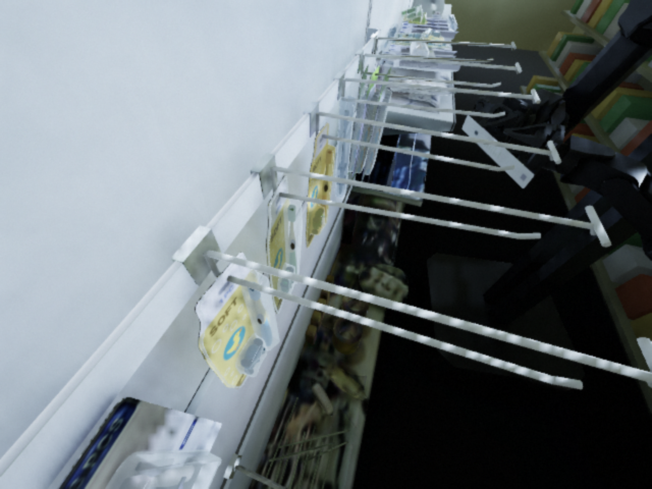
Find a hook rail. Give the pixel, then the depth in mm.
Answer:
(118,354), 144 mm

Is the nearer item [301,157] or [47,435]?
[47,435]

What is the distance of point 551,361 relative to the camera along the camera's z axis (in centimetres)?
110.9

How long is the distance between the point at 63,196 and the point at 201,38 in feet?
0.453

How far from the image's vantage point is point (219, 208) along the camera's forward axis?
0.255 m

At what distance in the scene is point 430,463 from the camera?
107.8 centimetres

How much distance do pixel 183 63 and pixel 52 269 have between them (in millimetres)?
147

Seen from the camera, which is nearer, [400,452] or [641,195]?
[641,195]

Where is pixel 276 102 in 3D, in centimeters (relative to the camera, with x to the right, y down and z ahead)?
(-5.8, -16.7, 30.8)

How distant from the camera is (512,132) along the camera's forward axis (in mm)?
567

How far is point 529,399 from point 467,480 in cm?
48.8

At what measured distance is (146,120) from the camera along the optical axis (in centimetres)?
16.0

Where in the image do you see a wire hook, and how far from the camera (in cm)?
(315, 119), 34.5 cm

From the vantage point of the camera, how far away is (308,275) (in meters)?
0.740

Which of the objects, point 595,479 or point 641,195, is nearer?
point 641,195

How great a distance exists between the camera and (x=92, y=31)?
12.3 cm

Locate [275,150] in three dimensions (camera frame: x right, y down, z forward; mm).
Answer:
(-52, -97, 268)

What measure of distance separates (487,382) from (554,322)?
434 mm

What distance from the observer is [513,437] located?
1.143 m
